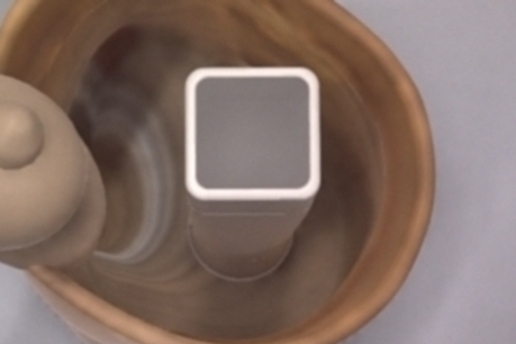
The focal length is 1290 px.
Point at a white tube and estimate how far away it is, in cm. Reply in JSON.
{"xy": [253, 144], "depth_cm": 20.3}
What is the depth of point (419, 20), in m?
0.286
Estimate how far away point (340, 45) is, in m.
0.218
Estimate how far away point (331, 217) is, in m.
0.276
